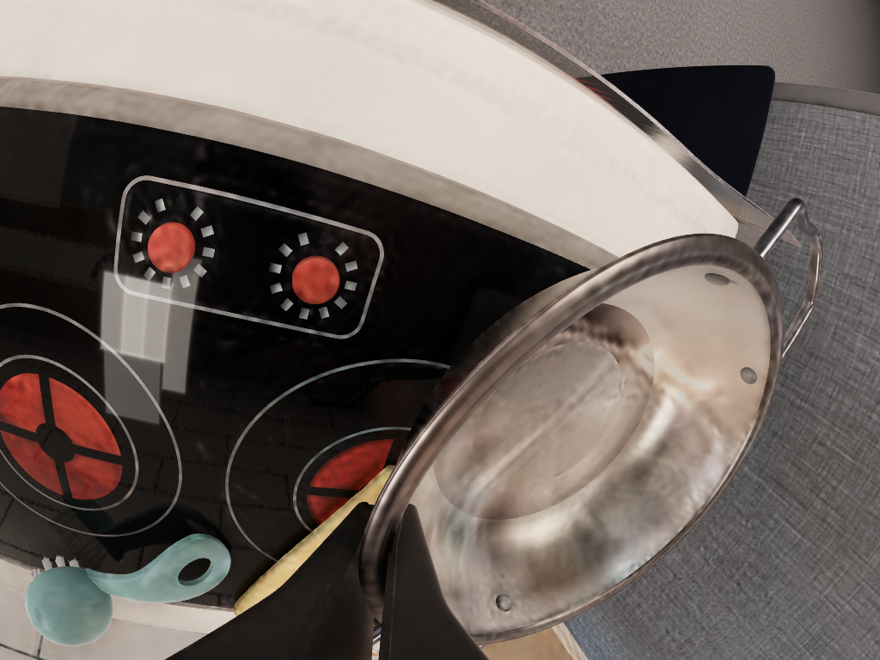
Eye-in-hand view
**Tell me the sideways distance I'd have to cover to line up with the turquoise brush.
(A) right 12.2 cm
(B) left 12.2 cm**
B

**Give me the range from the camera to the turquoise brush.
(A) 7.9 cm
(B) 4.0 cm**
A

